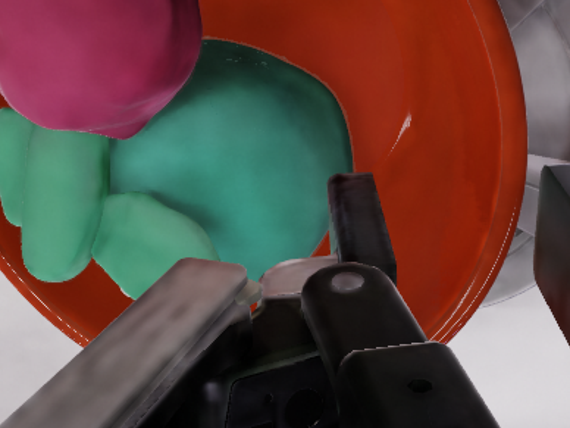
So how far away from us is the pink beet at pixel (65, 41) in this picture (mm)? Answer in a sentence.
The pink beet at pixel (65, 41) is at a depth of 211 mm.
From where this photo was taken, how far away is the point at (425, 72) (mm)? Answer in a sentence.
From where the picture was taken, the point at (425, 72) is about 263 mm away.
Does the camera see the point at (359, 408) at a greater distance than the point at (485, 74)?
no
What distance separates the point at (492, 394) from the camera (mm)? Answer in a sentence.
Measured from the camera, the point at (492, 394) is 334 mm away.
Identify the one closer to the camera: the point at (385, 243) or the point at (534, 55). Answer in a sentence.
Comparing the point at (385, 243) with the point at (534, 55), the nearer to the camera is the point at (385, 243).
